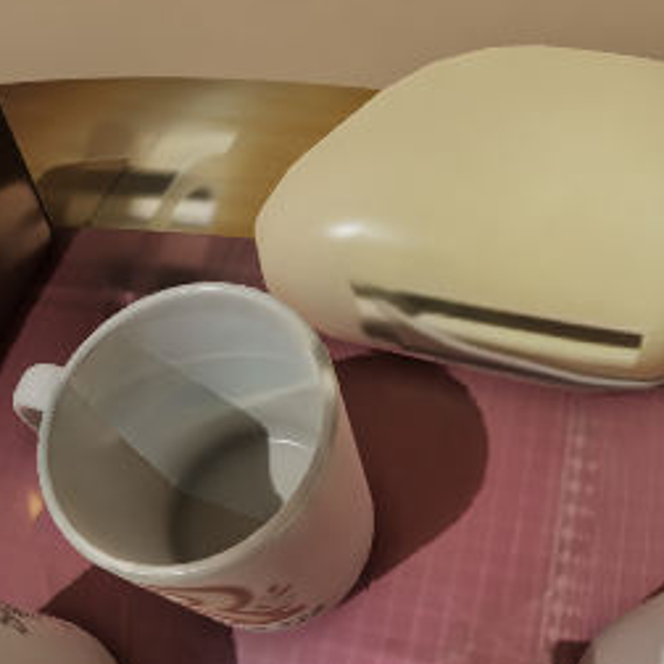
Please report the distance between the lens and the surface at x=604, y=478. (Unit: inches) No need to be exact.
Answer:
9 in
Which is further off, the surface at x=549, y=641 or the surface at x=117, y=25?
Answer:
the surface at x=117, y=25
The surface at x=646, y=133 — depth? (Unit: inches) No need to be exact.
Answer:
8 in
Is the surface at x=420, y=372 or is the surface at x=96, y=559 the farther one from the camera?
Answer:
the surface at x=420, y=372
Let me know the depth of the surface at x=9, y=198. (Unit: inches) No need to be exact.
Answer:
12 in
